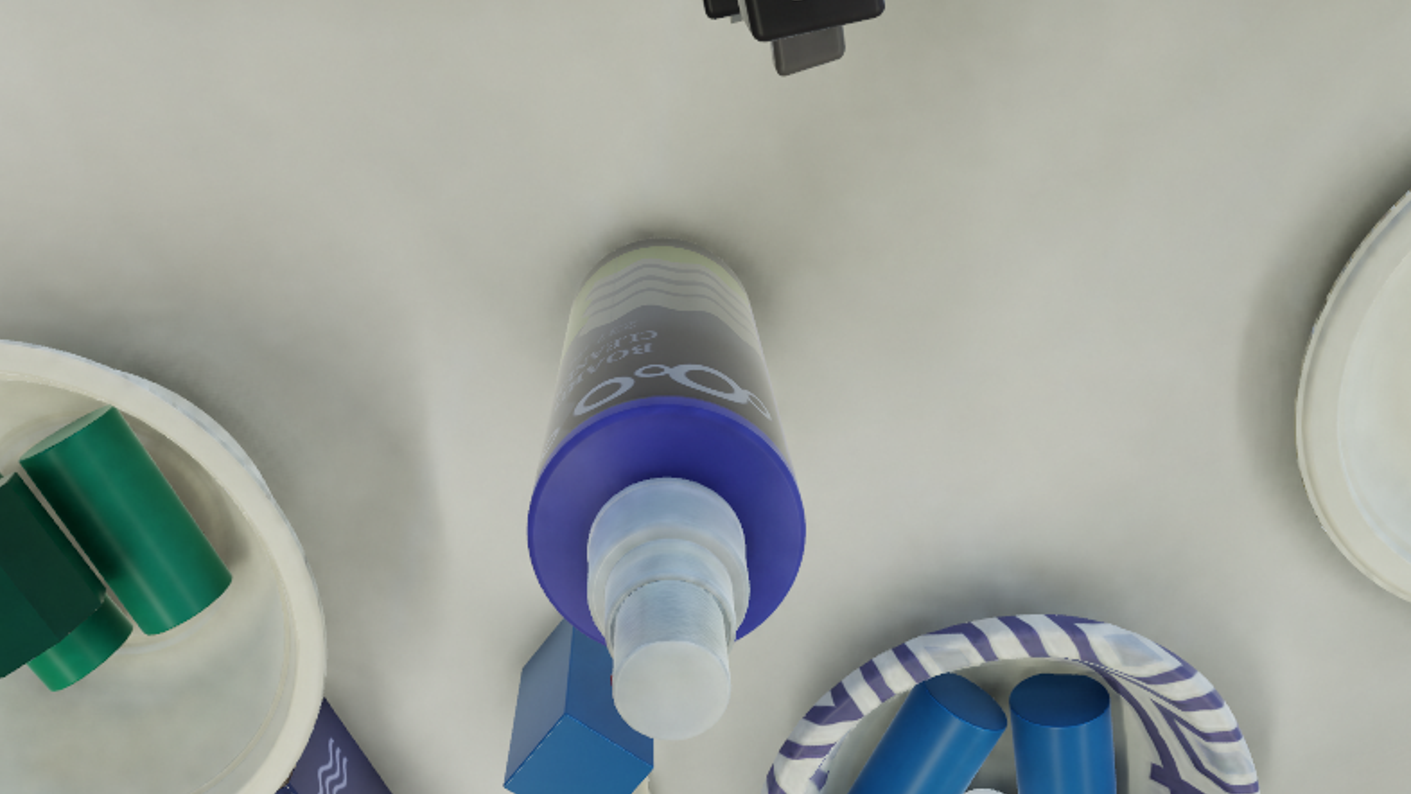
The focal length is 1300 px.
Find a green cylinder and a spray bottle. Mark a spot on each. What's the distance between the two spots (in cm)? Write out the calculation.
Green cylinder: pixel (164, 563), depth ≈ 36.1 cm
Spray bottle: pixel (654, 421), depth ≈ 22.8 cm
Offset in the image plane ≈ 14.1 cm
Depth offset = 36.1 - 22.8 = 13.3 cm
Distance = sqrt(offset in the image plane^2 + depth offset^2) = sqrt(14.1^2 + 13.3^2) = 19.4 cm
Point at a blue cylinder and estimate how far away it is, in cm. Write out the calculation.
Position in the image: (1067, 764)
Opposite edges: (1018, 784), (1114, 777)
Size in pixels = sqrt((1114 - 1018)^2 + (784 - 777)^2) = 96 px
Physical size ≈ 2.8 cm
Depth = focal length * physical size / size in pixels = 1300 * 2.8 / 96 = 37.9 cm
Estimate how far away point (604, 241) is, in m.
0.356
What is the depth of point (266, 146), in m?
0.347
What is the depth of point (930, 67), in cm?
33.9
